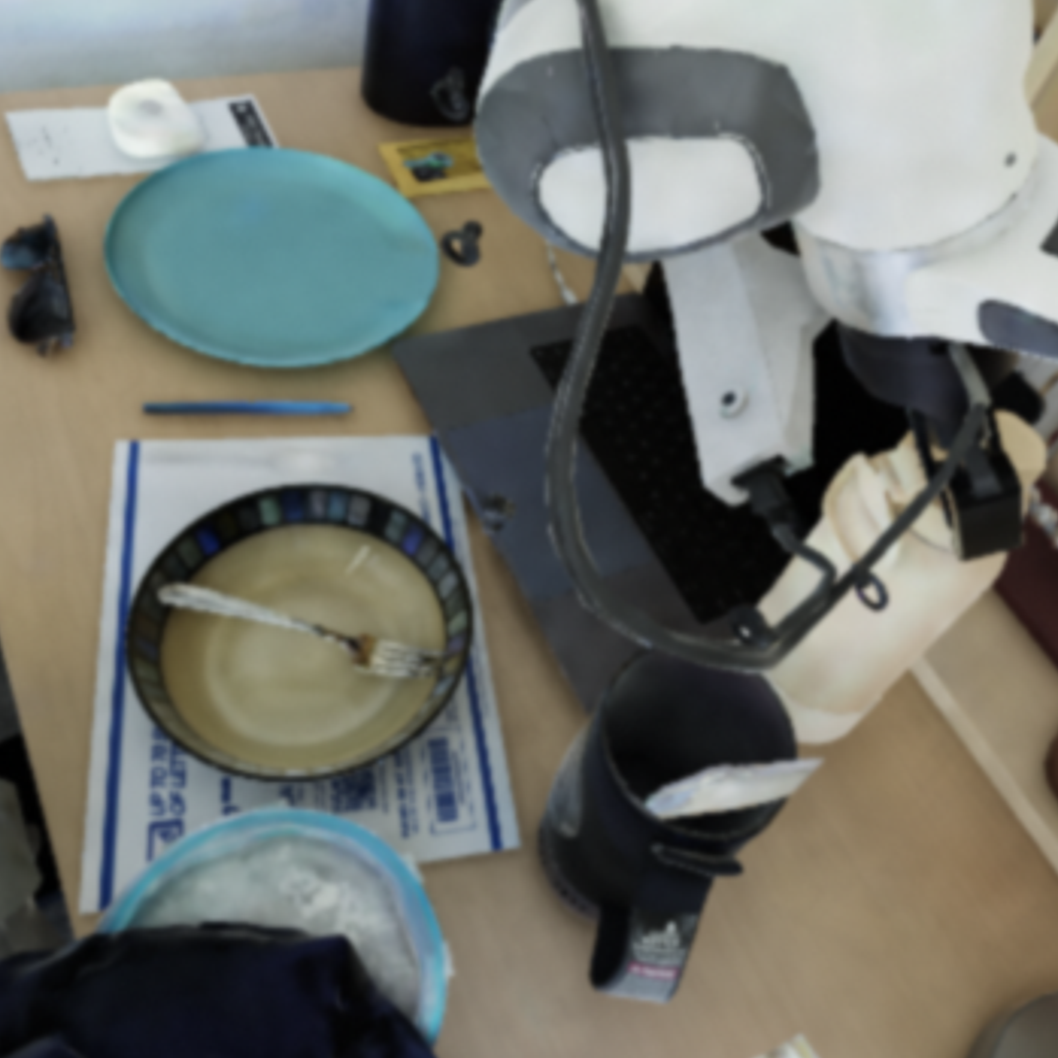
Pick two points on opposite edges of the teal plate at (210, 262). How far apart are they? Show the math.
Actual size ≈ 26.7 cm
Edges: (103, 256), (438, 256)
Size in the image = 438 − 103 = 335 px
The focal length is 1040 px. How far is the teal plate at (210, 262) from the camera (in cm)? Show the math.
Distance = focal length × actual size ÷ size in the image = 1040 × 26.7 ÷ 335 = 82.9 cm
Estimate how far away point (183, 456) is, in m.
0.741
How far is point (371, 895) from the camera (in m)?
0.522
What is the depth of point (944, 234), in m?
0.338
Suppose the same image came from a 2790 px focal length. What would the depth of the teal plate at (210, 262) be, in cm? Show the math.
Distance = focal length × actual size ÷ size in the image = 2790 × 26.7 ÷ 335 = 222.4 cm
